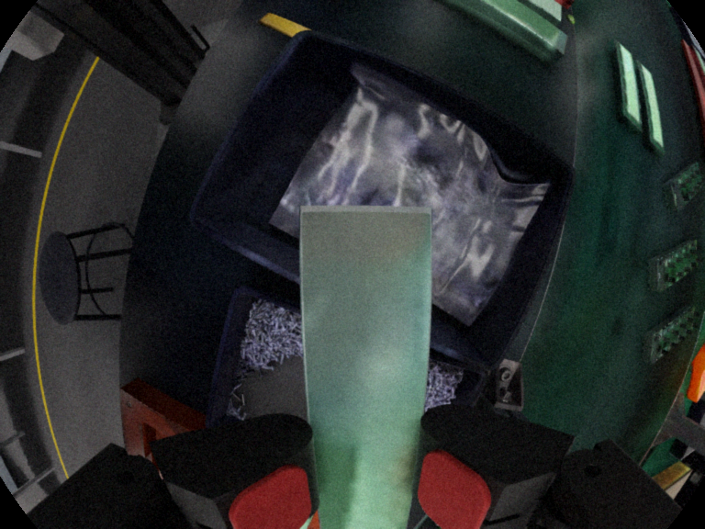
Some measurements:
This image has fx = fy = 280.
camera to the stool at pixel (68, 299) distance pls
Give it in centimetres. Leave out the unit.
55.4

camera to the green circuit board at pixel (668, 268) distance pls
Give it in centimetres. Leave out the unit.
20.4

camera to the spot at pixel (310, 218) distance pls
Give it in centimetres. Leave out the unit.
8.5

